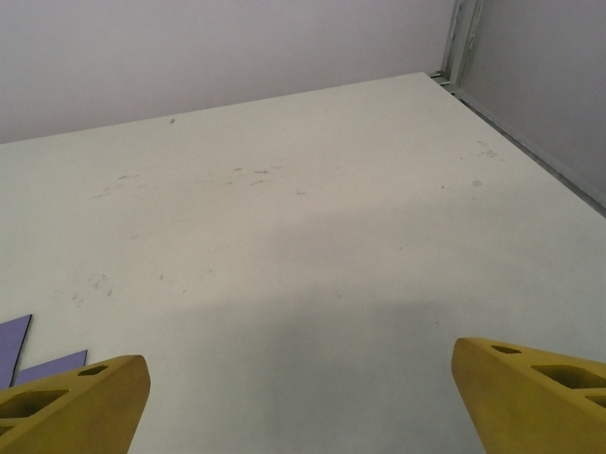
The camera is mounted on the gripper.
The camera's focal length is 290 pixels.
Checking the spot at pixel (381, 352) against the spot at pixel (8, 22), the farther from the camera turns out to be the spot at pixel (8, 22).
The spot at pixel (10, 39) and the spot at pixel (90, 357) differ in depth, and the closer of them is the spot at pixel (90, 357).
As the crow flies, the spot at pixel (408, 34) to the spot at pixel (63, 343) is 485mm.
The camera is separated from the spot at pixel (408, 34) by 389mm.
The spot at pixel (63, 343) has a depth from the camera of 175mm.
